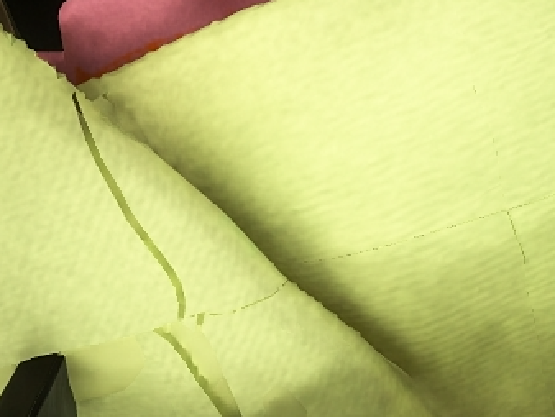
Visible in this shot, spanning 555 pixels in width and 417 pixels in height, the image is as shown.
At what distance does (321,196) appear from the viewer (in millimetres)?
159

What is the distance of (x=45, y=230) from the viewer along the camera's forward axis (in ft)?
0.456

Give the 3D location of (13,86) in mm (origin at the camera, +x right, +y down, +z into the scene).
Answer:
(-39, -18, 136)

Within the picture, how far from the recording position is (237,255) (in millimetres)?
149

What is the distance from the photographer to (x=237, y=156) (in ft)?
0.535

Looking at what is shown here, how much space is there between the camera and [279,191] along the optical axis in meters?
0.161

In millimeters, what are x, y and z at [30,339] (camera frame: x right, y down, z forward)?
(-40, 21, 151)

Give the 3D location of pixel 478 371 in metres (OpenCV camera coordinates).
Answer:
(0.038, 0.031, 0.176)

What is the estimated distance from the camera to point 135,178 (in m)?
0.141

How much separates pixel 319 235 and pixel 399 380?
3.1cm

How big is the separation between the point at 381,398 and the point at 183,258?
4.5 centimetres

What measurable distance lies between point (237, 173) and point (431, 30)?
0.042m

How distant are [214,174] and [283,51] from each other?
1.00 inches

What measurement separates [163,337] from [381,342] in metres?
0.042

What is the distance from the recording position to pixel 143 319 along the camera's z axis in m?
0.150

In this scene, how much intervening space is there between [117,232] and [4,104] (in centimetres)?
2.5

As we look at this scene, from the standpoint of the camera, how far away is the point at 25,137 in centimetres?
13.5

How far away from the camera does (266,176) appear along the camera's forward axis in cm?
16.2
